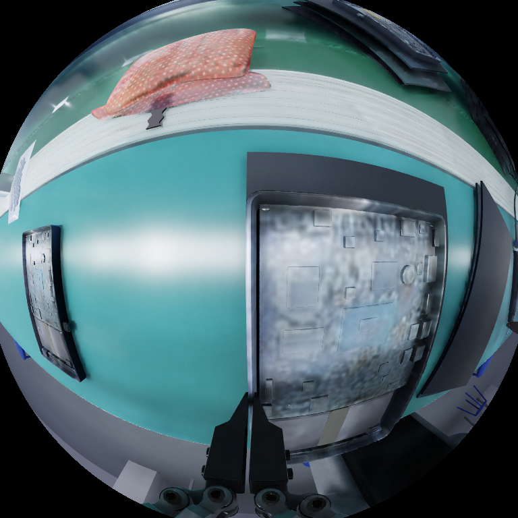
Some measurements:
- left-right and up-down from the gripper's centerline to the rail at pixel (427,138) (m; use signs: + is right and down): [0.205, -0.217]
- L/R of the dark grey rectangular sheet at pixel (436,376) w.r.t. gripper: right
- Wrist image vertical direction from the tool axis for the dark grey rectangular sheet at pixel (436,376): down
- the red plastic bag at pixel (218,61) lateral offset from the gripper axis (m; use signs: + is right): -0.035
- the rail at pixel (427,138) forward distance from tips along the gripper's pointing direction (m): 0.045
